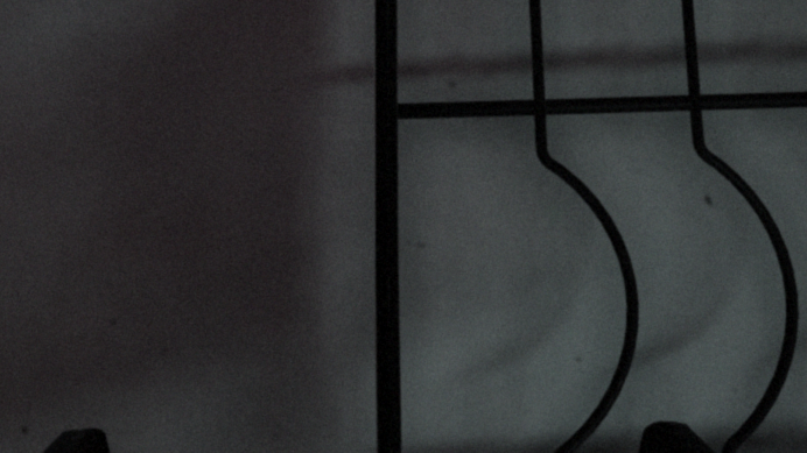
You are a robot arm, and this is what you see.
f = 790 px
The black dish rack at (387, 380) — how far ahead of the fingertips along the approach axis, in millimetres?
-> 14 millimetres
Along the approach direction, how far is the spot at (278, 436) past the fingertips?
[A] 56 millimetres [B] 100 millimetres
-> [A] 56 millimetres
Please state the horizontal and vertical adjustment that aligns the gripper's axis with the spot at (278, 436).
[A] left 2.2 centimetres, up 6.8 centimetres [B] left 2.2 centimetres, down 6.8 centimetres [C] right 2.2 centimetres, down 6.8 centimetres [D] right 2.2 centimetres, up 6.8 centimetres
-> [B] left 2.2 centimetres, down 6.8 centimetres
